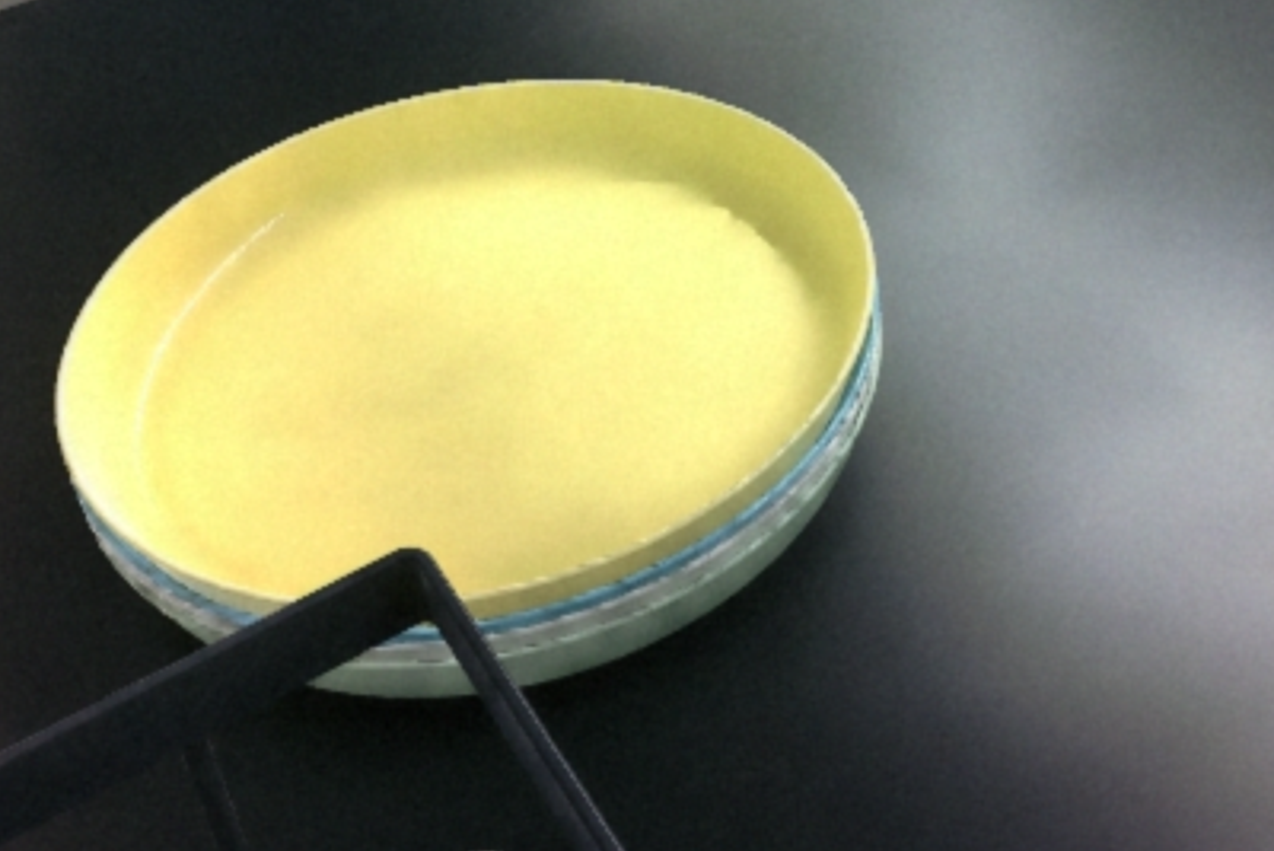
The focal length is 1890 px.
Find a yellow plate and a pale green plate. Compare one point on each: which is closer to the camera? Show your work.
Yellow plate: pixel (386, 313), depth ≈ 45.4 cm
Pale green plate: pixel (686, 600), depth ≈ 36.9 cm
Comparison: 36.9 < 45.4
Answer: pale green plate
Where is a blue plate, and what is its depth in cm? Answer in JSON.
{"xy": [597, 594], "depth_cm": 35.6}
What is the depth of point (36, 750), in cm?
21.7
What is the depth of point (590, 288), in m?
0.453
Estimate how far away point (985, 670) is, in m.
0.371
